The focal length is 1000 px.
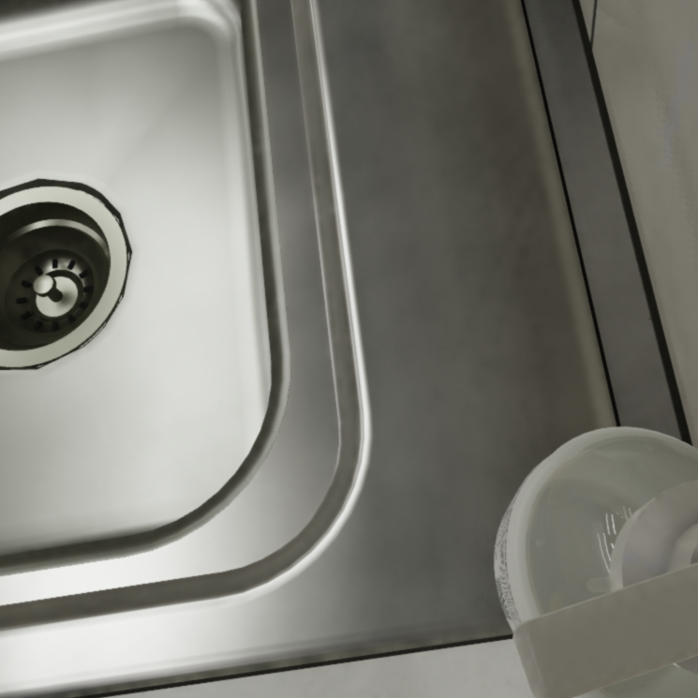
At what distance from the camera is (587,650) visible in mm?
108

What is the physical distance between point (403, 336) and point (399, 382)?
0.02 metres

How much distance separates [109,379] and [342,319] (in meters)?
0.18

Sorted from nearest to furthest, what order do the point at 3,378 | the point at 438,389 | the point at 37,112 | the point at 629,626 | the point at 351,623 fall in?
the point at 629,626 < the point at 351,623 < the point at 438,389 < the point at 3,378 < the point at 37,112

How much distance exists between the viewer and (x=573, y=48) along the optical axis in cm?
39.0

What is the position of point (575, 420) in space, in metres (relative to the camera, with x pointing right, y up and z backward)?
(0.077, -0.024, -0.336)

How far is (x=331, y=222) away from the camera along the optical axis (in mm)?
379

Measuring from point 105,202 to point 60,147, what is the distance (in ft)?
0.15

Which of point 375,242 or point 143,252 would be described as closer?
point 375,242

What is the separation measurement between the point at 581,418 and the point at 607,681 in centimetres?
23.3

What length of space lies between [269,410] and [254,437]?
0.11 meters

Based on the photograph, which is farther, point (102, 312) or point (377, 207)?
point (102, 312)

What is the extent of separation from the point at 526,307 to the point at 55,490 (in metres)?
0.25

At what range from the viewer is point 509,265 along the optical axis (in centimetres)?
35.9

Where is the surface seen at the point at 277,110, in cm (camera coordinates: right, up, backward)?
(-2.9, 9.8, -40.8)

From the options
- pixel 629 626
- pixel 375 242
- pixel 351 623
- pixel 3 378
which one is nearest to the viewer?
pixel 629 626

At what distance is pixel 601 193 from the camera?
367 millimetres

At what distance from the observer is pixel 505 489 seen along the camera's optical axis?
33.2cm

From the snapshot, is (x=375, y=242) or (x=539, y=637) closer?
(x=539, y=637)

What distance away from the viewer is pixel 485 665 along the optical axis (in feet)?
1.04

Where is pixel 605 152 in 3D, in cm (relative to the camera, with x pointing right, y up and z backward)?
(9.7, 7.5, -37.2)

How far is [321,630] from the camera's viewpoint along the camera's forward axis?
0.33m

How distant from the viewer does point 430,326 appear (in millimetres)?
356
